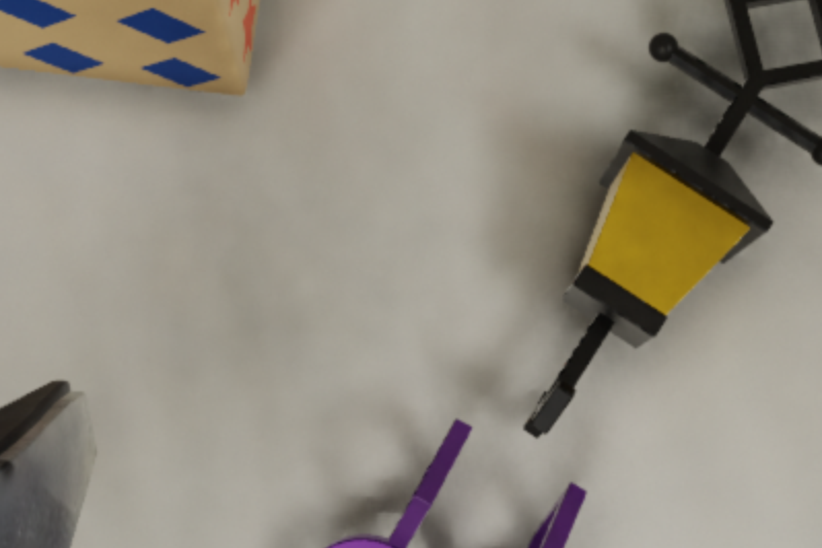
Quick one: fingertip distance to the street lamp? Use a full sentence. Measured at the fingertips, my distance to the street lamp is 75 millimetres.
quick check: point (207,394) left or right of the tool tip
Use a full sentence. Relative to the end effector, point (207,394) falls on the left.
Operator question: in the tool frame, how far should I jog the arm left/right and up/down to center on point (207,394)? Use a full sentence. The in-plane displacement from the gripper axis to point (207,394) amounts to 45 millimetres left and 34 millimetres down.
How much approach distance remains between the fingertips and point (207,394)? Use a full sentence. The fingertips would come level with point (207,394) after a forward move of 63 millimetres.
